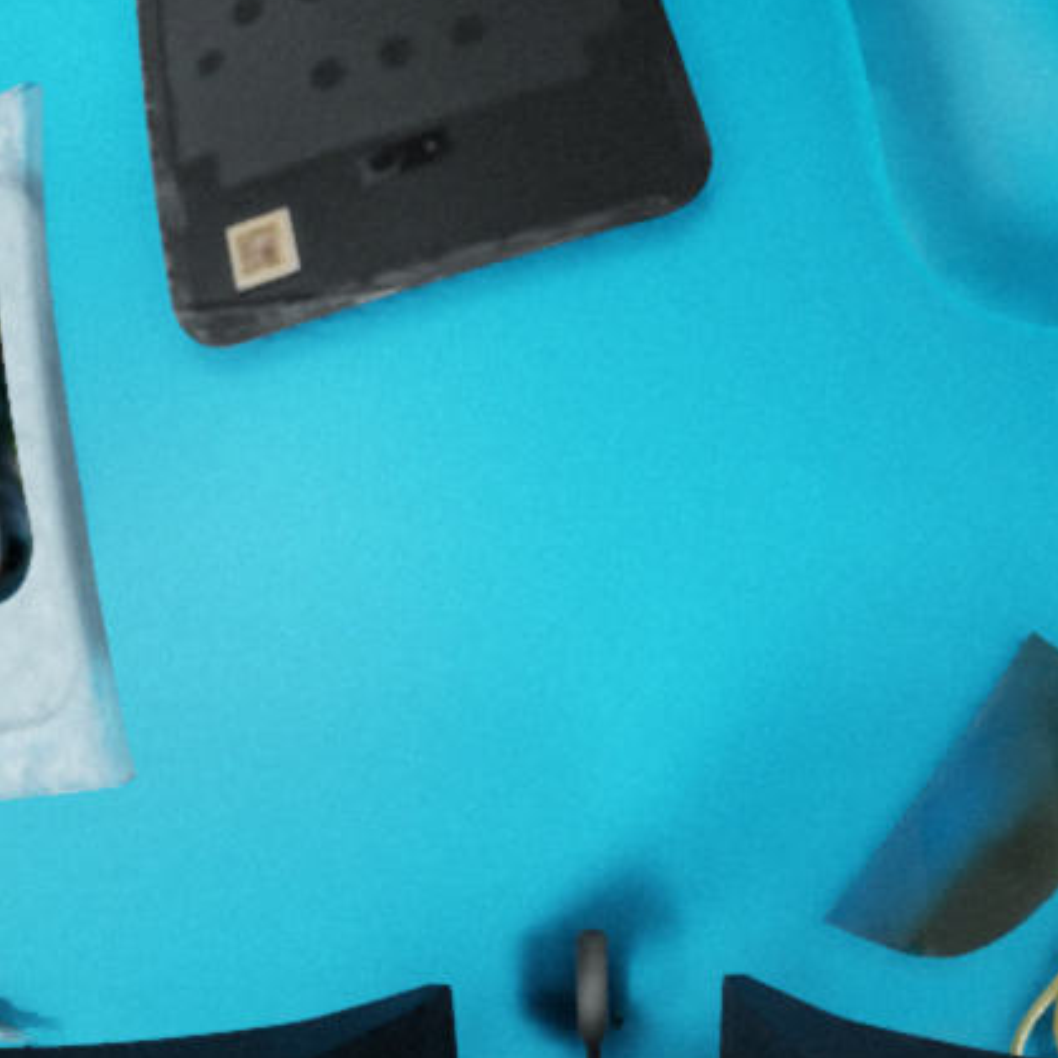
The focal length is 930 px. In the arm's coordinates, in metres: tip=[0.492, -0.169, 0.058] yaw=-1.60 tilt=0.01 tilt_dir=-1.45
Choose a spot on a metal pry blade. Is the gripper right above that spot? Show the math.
Metal pry blade: at (1051, 778)
Spot straight below the gripper: (589, 993)
Gap right in the picture ≈ 0.062 m
Gap up in the picture ≈ 0.027 m
Picture right, in the arm's axes = (cos(yaw), sin(yaw)) = (cos(-1.60), sin(-1.60)) = (-0.029, -1.000)
Picture up, in the arm's axes = (-sin(yaw), cos(yaw)) = (1.000, -0.029)
Move = gap right * picture right + gap up * picture up = 0.062 * (-0.029, -1.000) + 0.027 * (1.000, -0.029) = (0.025, -0.063) m
Goal = tip + move = (0.492, -0.169) + (0.025, -0.063) = (0.517, -0.232) m
Length of the move = sqrt(0.025^2 + (-0.063)^2) = 0.068 m
Lined up (within 0.02 m)? 0.068 >= 0.02, so no
